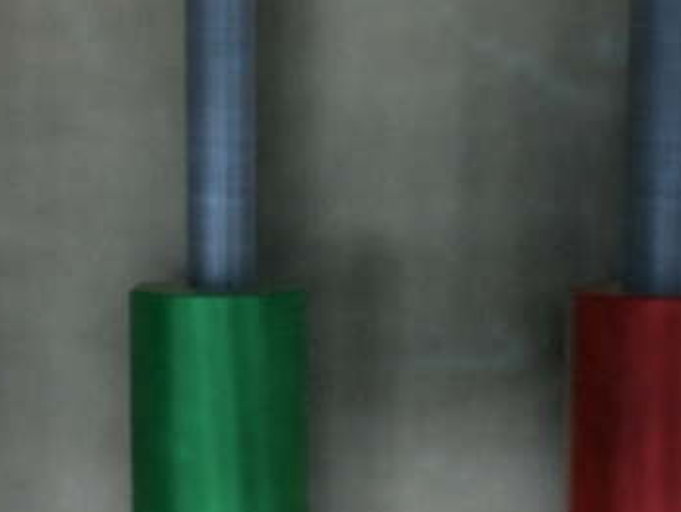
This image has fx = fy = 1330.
depth reading for the spot at <318, 183>: 15 cm
the spot at <141, 154> distance from lens: 14 cm
viewer distance to the spot at <78, 20>: 14 cm
the spot at <129, 86> depth from viewpoint: 14 cm
